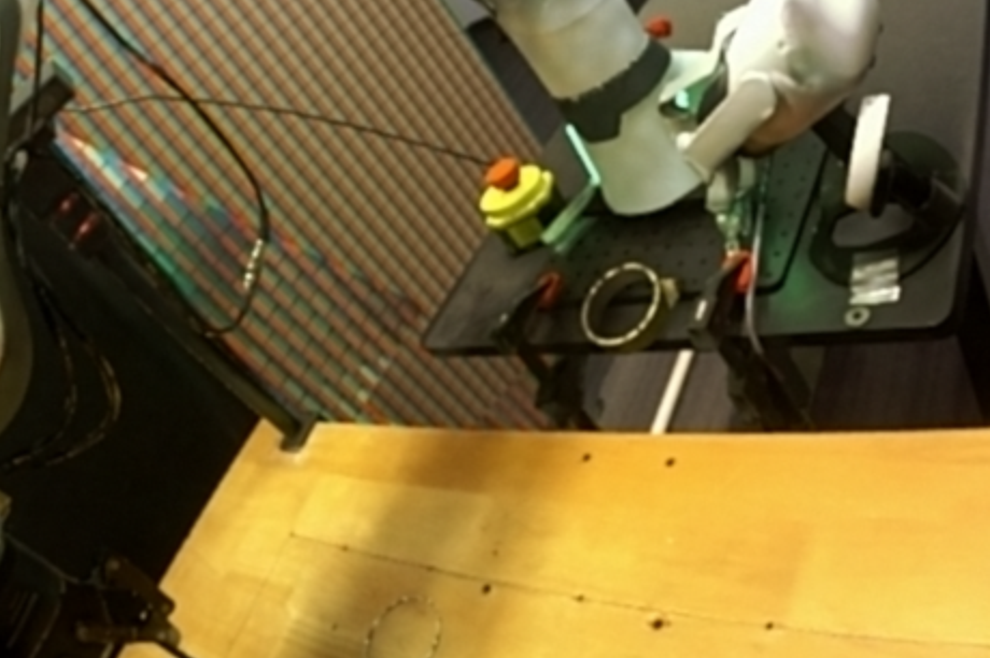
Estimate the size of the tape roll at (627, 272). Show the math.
Physical size ≈ 8.4 cm
Opposite edges: (606, 351), (648, 268)
Size in pixels = √((648 − 606)² + (351 − 268)²) = 93 px
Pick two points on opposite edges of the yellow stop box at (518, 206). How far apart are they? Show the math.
Physical size ≈ 9.3 cm
Opposite edges: (488, 223), (557, 184)
Size in pixels = √((557 − 488)² + (223 − 184)²) = 79 px
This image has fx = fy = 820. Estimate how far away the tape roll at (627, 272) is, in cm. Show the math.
Depth = focal length × physical size ÷ size in pixels = 820 × 8.4 ÷ 93 = 74.1 cm
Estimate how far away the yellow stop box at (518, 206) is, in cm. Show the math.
Depth = focal length × physical size ÷ size in pixels = 820 × 9.3 ÷ 79 = 96.5 cm
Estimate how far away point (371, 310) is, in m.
1.498
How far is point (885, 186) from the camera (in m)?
0.580
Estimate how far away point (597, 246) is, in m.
0.868
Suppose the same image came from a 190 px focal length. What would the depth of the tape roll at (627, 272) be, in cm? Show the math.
Depth = focal length × physical size ÷ size in pixels = 190 × 8.4 ÷ 93 = 17.2 cm
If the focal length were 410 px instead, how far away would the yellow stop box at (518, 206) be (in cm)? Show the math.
Depth = focal length × physical size ÷ size in pixels = 410 × 9.3 ÷ 79 = 48.3 cm
